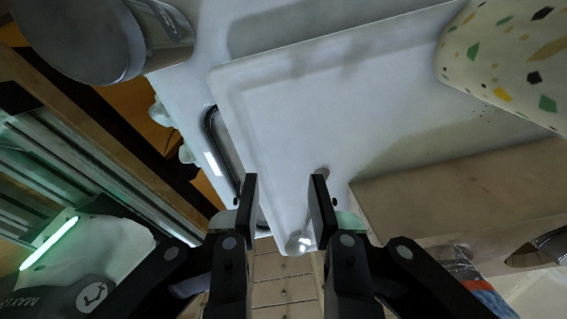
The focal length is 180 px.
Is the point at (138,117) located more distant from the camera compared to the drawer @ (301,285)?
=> Nope
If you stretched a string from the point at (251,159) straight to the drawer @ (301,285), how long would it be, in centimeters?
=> 143.1
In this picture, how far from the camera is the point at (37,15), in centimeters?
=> 7.1
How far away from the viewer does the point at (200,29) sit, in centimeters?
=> 15.4
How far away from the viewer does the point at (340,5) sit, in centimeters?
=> 15.4
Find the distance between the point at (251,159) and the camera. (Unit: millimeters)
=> 184
